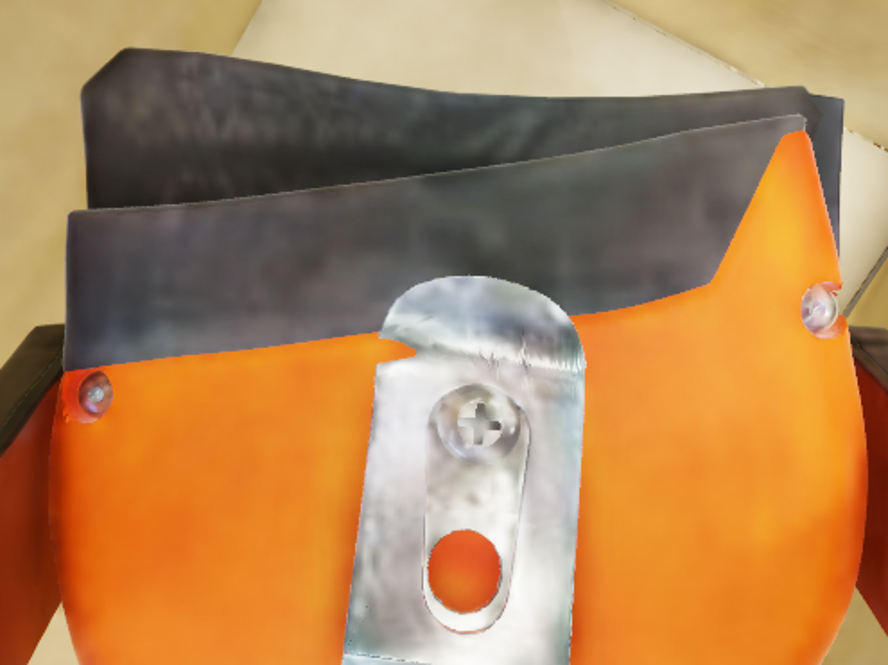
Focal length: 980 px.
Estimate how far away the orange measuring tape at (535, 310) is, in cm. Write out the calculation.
Actual size ~ 7.6 cm
Edge pixels: (56, 410), (866, 458)
Apparent size = sqrt((866 - 56)**2 + (458 - 410)**2) = 811 px
Distance = focal length * actual size / apparent size = 980 * 7.6 / 811 = 9.2 cm
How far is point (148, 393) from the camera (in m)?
0.09
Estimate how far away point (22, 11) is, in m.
0.16
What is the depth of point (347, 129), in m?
0.10
